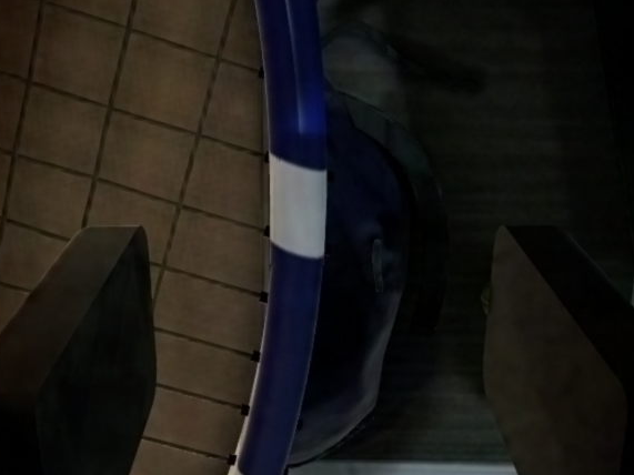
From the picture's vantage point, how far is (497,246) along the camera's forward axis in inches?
3.35

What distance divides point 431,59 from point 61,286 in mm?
862

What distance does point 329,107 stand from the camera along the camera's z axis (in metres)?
0.854

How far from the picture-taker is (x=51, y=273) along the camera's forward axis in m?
0.069

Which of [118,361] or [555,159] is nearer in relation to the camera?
[118,361]

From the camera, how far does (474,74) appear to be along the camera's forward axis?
0.894 meters

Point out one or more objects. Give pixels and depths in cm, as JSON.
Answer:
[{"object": "tennis racket", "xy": [253, 458], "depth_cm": 15.9}]

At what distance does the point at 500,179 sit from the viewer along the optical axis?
93.7 cm

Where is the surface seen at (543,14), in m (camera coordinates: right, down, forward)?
(0.259, -0.255, 0.872)

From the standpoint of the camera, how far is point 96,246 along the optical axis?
2.98 inches

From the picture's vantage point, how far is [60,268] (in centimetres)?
7.0

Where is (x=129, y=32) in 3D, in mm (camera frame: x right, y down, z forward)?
(-35, -38, 139)

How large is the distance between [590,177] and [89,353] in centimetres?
94.7

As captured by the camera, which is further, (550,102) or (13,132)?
(550,102)

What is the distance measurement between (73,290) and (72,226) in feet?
0.348

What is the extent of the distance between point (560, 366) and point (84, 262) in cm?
4.4

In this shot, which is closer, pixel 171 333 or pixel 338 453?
pixel 171 333

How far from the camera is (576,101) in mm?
906
